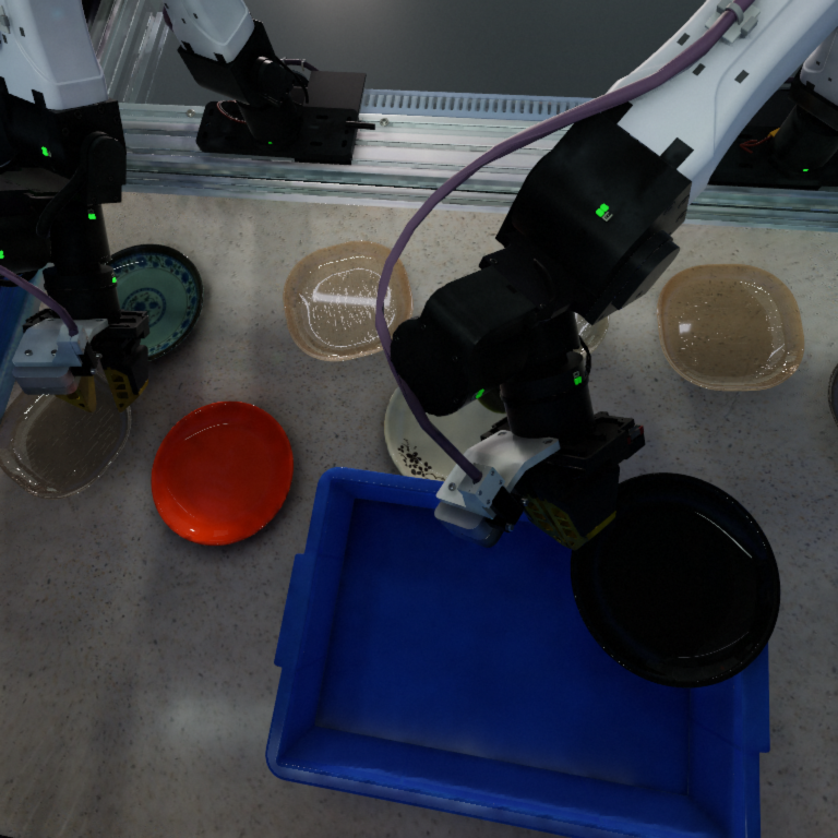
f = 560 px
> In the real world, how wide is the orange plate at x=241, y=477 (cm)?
15.1
